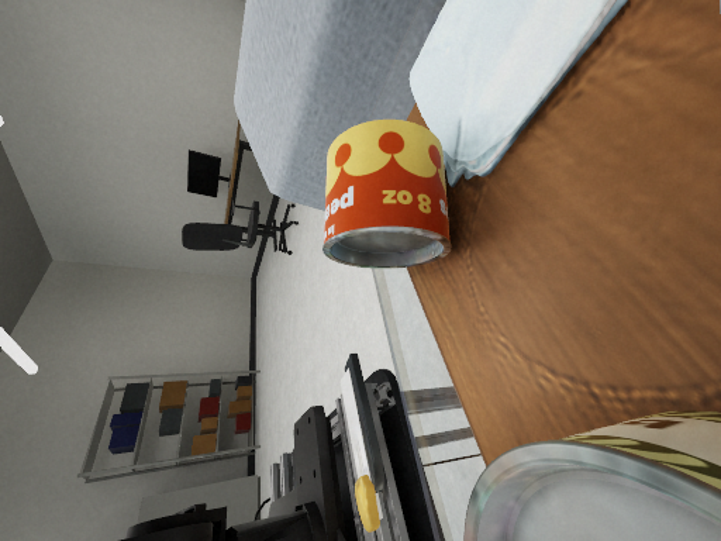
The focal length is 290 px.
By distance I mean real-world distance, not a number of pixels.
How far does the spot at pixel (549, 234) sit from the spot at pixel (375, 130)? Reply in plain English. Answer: It's about 3.4in.
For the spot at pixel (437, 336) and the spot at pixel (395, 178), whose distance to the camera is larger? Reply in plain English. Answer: The spot at pixel (437, 336) sits farther back.
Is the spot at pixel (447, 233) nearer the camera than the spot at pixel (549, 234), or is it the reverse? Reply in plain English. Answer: Pretty sure it's the spot at pixel (549, 234).
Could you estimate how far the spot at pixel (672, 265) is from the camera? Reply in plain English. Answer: I'd estimate 3.2in.
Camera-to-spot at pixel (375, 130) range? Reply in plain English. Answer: I'd estimate 5.3in.
